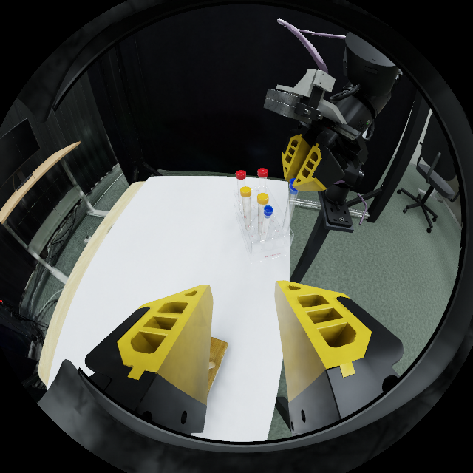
<question>Is it pixel (231, 208) or the blue capped test tube at (293, 199) that's closer to the gripper fingers?</question>
<answer>blue capped test tube at (293, 199)</answer>
<question>Tell me how much farther the gripper must advance to line up with pixel (276, 103). (Unit: centimetres) A rough figure will do.</question>
<answer>11</answer>
<question>Which vertical adjustment, up or down in the camera picture, aims the jaws straight at pixel (293, 166)?</question>
<answer>up</answer>
